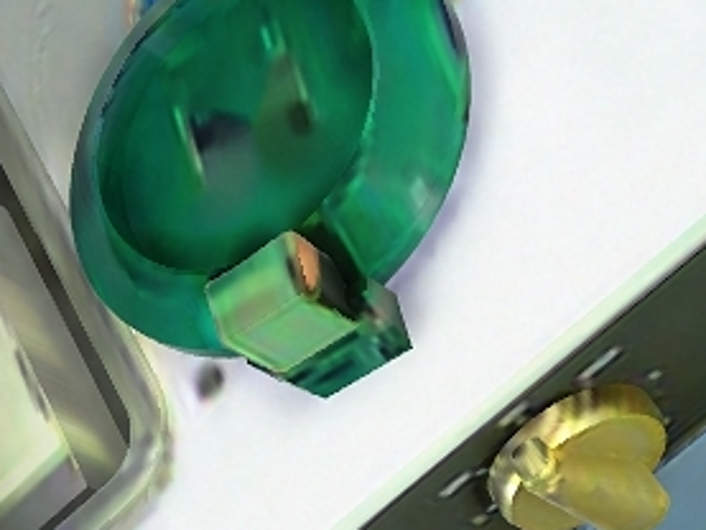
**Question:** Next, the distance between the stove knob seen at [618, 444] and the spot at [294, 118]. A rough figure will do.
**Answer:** ~10 centimetres.

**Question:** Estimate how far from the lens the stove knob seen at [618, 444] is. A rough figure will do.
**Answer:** ~44 centimetres.

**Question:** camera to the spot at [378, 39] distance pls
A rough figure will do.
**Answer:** ~45 centimetres.

